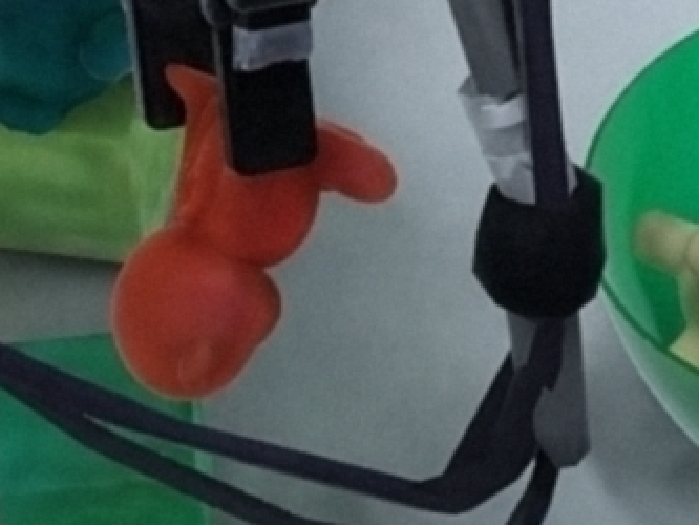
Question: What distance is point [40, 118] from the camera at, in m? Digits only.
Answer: 1.33

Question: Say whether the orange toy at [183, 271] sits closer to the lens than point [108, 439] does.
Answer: no

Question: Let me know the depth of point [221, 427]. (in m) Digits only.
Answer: 1.33

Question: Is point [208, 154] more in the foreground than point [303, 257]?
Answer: yes

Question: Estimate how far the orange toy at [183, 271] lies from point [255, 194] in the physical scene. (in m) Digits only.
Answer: 0.03

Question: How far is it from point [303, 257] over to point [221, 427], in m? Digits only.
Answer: 0.07

